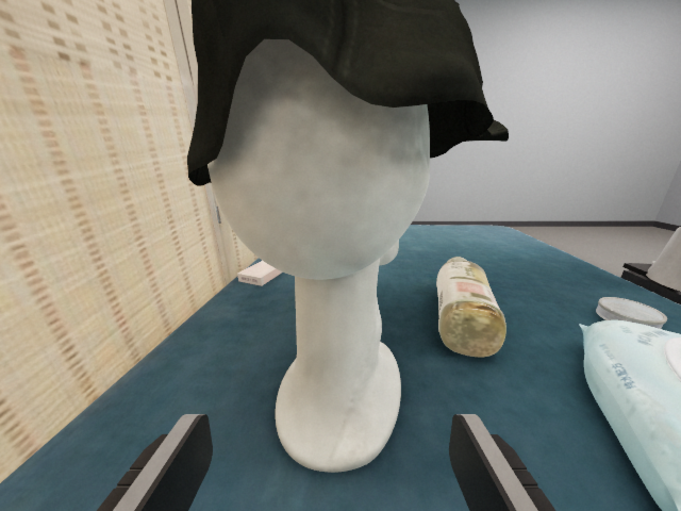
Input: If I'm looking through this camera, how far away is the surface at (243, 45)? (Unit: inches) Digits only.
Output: 2.6
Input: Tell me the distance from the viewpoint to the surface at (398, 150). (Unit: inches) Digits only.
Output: 3.9
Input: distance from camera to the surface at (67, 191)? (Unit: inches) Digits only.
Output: 12.8
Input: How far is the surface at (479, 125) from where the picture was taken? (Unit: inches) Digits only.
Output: 4.7
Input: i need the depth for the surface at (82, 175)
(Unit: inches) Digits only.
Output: 13.3
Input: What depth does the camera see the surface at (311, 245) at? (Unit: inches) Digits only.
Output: 4.1
